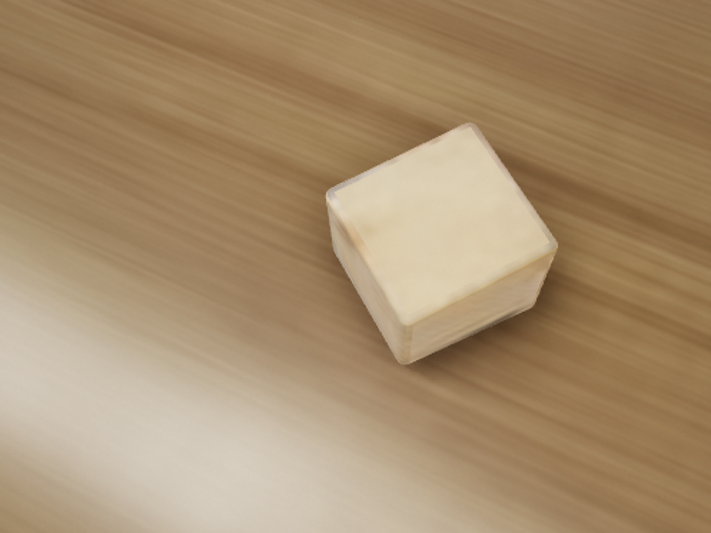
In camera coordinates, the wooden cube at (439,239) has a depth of 14.1 cm.
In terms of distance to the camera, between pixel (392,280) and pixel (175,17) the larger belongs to pixel (175,17).
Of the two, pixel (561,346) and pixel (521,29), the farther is pixel (521,29).
